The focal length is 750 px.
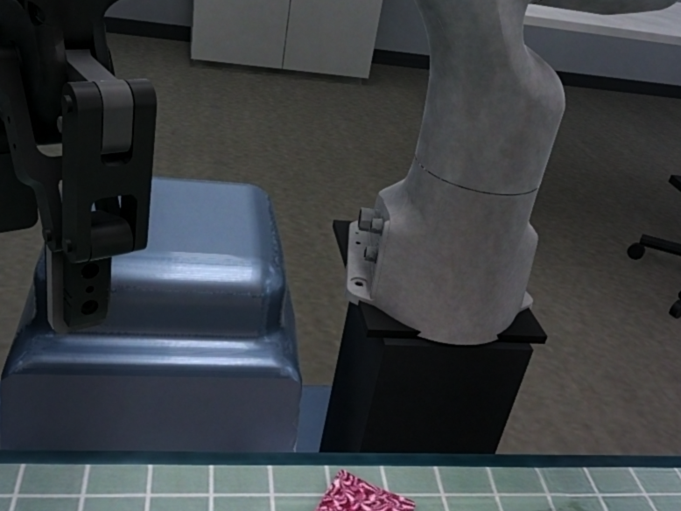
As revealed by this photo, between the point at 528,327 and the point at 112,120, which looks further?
the point at 528,327

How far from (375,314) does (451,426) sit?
0.140m

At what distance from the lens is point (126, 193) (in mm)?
234

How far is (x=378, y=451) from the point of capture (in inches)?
27.98

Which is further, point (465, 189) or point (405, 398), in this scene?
point (405, 398)

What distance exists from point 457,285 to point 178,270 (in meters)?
0.241

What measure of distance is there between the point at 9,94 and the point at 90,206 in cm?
4.9

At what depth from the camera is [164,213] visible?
2.357 ft

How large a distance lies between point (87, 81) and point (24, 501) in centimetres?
32.2

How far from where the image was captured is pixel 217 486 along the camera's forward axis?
1.559 ft

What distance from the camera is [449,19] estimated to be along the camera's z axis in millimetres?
544

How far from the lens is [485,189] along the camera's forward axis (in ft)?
1.967

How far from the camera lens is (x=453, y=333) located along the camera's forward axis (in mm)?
652

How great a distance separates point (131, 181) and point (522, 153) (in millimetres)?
415

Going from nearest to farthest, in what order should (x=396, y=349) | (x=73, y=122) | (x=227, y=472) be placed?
(x=73, y=122) < (x=227, y=472) < (x=396, y=349)

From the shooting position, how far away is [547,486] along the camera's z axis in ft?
1.717

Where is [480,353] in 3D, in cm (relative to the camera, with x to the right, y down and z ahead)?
(12.6, 8.9, 66.7)

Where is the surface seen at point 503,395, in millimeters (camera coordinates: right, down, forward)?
(154, 132, 698)

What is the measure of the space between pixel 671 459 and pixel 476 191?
0.258 metres

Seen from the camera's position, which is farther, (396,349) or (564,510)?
(396,349)

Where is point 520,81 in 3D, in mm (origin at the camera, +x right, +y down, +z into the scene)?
(133, -128, 556)

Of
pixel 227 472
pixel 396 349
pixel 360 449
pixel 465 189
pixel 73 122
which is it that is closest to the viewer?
pixel 73 122

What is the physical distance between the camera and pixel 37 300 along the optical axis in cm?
64.0
